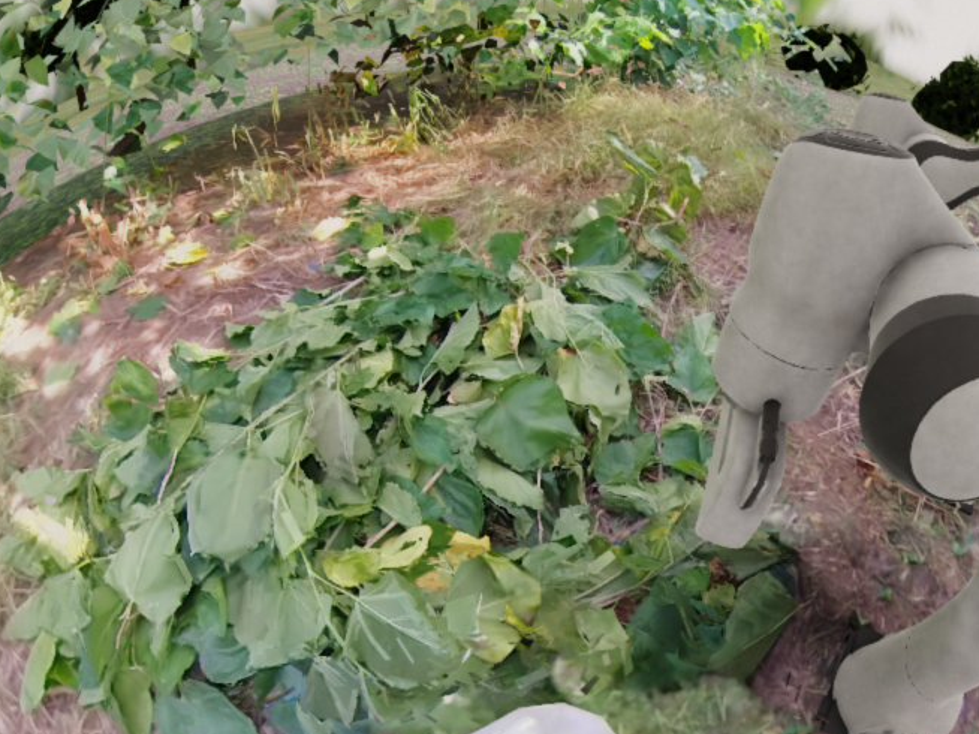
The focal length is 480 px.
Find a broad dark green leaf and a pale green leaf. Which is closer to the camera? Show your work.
Broad dark green leaf: at (502, 429), depth ≈ 67.0 cm
Pale green leaf: at (577, 381), depth ≈ 76.1 cm
Comparison: 67.0 < 76.1
Answer: broad dark green leaf
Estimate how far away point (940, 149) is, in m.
0.425
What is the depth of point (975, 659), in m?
0.250
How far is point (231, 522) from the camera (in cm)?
45.6
